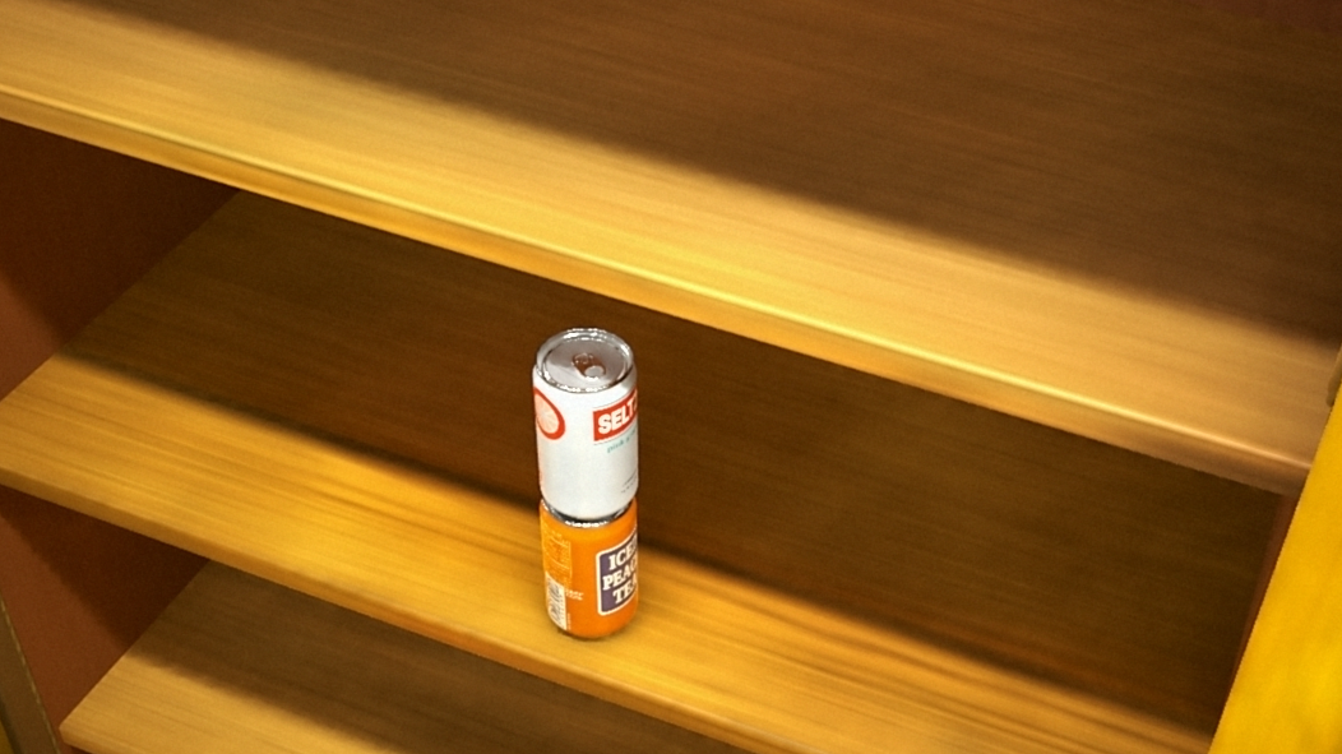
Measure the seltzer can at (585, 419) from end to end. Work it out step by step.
Actual span ≈ 11.3 cm
Opposite edges: (583, 328), (588, 520)
Apparent span = √((588 - 583)² + (520 - 328)²) = 192 px
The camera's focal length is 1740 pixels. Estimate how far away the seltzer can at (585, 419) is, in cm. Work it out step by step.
Depth = focal length · actual span / apparent span = 1740 · 11.3 / 192 = 102.4 cm
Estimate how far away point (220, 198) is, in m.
1.405
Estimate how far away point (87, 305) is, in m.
1.288
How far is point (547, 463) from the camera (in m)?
0.995
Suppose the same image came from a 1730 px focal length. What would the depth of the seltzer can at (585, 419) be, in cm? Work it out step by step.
Depth = focal length · actual span / apparent span = 1730 · 11.3 / 192 = 101.8 cm
